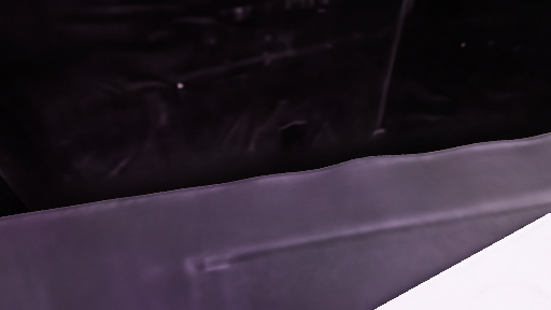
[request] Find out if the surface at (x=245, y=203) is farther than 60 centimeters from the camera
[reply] Nope
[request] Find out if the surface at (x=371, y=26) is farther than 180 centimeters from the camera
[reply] Nope
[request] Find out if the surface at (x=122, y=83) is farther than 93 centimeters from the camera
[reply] Nope
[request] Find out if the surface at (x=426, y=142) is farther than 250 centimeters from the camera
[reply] Nope
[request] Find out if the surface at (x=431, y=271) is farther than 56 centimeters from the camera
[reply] Nope
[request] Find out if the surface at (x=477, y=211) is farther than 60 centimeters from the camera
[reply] Nope
